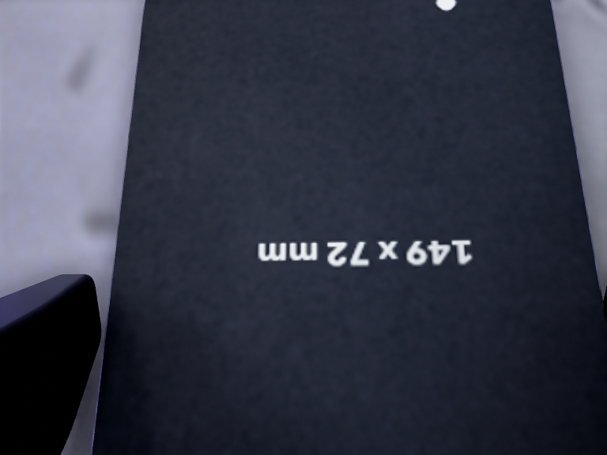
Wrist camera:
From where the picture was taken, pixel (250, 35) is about 0.10 m away.
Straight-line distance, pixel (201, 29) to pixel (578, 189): 0.07 m.
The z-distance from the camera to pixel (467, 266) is 0.08 m.
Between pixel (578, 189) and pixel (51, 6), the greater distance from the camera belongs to pixel (51, 6).
